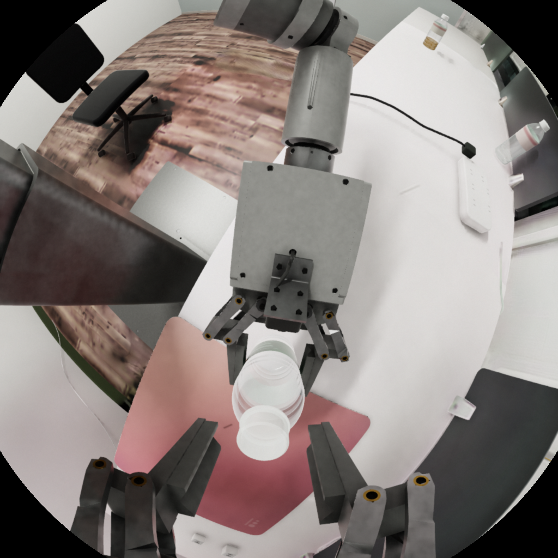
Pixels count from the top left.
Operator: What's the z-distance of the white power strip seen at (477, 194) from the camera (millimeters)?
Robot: I'd say 333 mm.
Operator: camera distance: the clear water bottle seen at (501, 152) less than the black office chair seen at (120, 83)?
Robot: Yes
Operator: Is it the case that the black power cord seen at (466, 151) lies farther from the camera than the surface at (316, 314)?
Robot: Yes
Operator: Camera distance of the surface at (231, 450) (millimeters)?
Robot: It's about 316 mm away.
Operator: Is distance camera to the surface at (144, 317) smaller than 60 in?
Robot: Yes
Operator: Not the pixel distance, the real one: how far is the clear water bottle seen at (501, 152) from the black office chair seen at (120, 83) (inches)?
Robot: I get 73.0 in.
